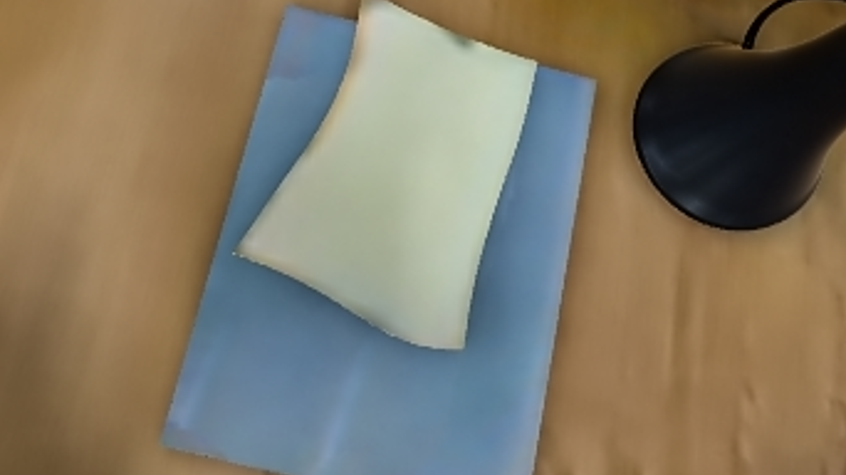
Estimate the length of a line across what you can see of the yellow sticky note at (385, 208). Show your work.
Actual span ≈ 14.2 cm
Edges: (345, 306), (458, 34)
Span in pixels = sqrt((458 - 345)^2 + (306 - 34)^2) = 295 px
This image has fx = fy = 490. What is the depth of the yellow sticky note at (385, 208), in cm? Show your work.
Distance from the camera = focal length * actual span / span in pixels = 490 * 14.2 / 295 = 23.6 cm
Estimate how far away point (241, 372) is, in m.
0.223
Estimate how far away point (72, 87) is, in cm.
24.9
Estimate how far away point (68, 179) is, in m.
0.241
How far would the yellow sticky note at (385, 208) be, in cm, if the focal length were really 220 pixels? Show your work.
Distance from the camera = focal length * actual span / span in pixels = 220 * 14.2 / 295 = 10.6 cm
